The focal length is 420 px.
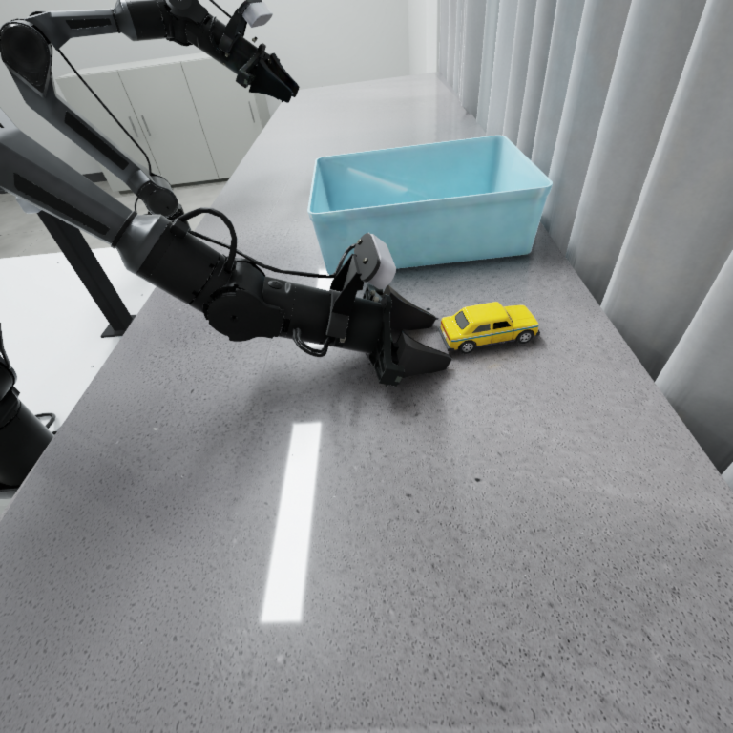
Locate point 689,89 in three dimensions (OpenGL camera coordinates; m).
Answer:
(0.264, 0.227, -0.339)

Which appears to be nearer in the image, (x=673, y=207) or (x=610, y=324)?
(x=673, y=207)

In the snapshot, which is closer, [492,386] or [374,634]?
[374,634]

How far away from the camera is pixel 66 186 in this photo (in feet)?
1.03

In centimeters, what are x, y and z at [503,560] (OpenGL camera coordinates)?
(10.0, -14.1, -30.2)

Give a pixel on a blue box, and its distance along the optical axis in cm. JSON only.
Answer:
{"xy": [389, 198], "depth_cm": 75.2}

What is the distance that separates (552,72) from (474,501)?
645mm

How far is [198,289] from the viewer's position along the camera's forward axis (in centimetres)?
36.8

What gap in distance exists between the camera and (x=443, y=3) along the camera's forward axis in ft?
5.10

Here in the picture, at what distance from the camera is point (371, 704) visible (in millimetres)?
250

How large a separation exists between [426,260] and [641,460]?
0.37m

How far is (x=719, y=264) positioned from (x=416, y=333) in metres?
0.30

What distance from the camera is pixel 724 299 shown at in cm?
32.4

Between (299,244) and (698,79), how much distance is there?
52.9 cm

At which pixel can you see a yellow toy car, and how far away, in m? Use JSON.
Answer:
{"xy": [498, 326], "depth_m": 0.464}

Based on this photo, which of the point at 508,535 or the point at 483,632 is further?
the point at 508,535

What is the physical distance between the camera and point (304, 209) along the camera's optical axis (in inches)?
31.84

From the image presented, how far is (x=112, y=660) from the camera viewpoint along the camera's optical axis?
0.921ft

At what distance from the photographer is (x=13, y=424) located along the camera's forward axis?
1.556 feet
